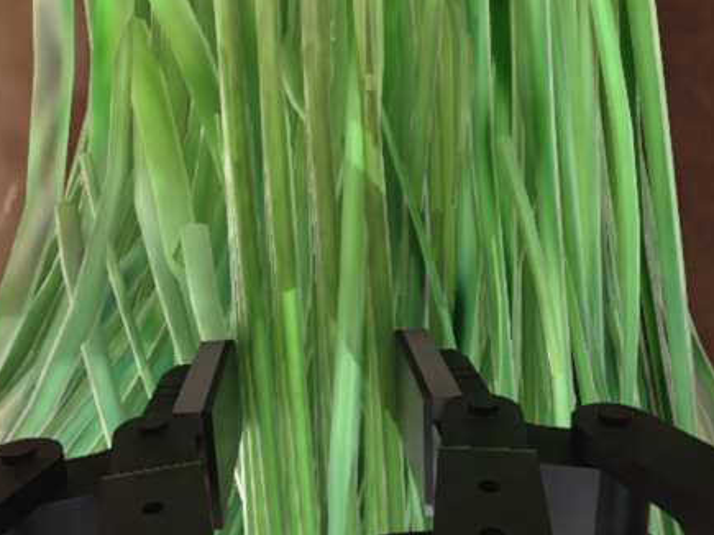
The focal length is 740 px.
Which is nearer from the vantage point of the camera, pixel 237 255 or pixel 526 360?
pixel 237 255

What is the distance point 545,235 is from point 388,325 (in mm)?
38

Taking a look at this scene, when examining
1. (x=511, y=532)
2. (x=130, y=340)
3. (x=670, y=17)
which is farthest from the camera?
(x=670, y=17)

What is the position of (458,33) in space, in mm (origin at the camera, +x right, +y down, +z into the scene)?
(19, -45, 142)

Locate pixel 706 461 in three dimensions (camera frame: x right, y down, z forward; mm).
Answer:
(45, 25, 97)

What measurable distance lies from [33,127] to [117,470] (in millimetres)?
87

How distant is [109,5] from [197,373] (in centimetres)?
7.5

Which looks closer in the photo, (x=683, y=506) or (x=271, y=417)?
(x=683, y=506)

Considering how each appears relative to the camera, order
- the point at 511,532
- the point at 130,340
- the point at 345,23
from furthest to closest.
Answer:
the point at 130,340 > the point at 345,23 > the point at 511,532

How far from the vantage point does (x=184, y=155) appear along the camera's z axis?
15.7 centimetres

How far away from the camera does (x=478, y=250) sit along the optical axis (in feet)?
0.52

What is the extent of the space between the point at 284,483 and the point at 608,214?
3.84 inches

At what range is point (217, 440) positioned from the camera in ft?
0.40

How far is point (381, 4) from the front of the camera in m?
0.14

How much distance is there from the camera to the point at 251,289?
0.486 feet

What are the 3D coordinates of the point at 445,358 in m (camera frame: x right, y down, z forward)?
(0.018, 0.018, 0.147)

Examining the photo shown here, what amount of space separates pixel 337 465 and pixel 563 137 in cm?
8.6

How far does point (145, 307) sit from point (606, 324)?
0.358 ft

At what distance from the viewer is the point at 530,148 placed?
0.16m

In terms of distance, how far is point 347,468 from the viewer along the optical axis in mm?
160

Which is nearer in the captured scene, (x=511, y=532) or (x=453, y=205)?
(x=511, y=532)

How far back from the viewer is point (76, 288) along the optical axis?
0.16 meters

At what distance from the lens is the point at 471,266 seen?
0.517 feet
